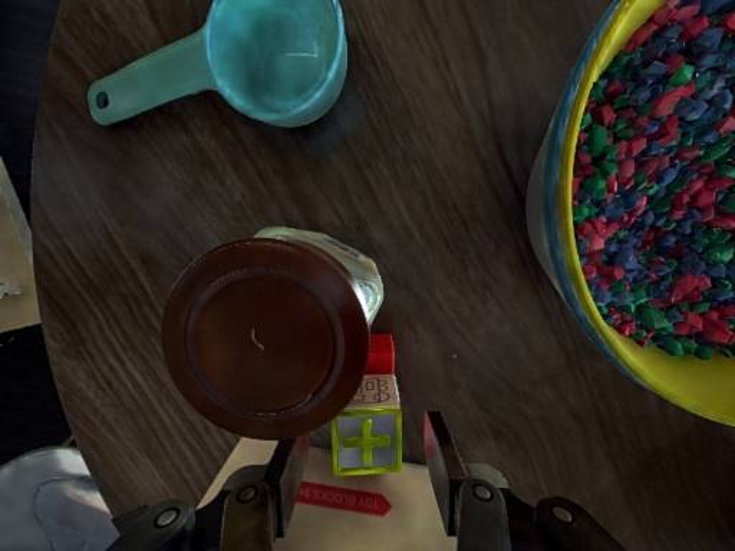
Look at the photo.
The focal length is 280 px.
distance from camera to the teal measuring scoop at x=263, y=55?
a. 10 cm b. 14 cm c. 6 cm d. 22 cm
b
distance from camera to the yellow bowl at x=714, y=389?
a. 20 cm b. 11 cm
b
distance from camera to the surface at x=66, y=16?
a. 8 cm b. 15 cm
b
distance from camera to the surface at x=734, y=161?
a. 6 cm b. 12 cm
b
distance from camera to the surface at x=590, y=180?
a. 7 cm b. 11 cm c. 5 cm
b
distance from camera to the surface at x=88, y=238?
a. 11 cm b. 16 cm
b
